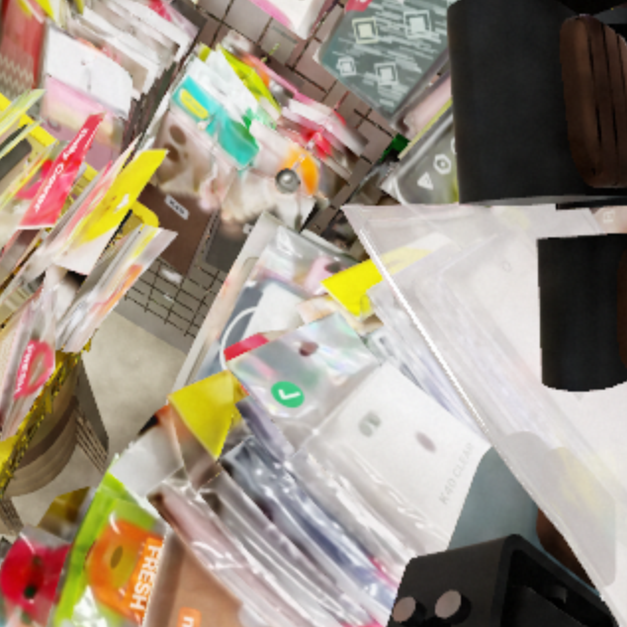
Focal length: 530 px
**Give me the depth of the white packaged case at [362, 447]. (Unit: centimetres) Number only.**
21.4

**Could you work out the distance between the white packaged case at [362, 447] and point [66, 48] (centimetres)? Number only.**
44.6

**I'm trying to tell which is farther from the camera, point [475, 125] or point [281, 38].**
point [281, 38]

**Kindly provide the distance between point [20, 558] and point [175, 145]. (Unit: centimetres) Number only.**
38.2

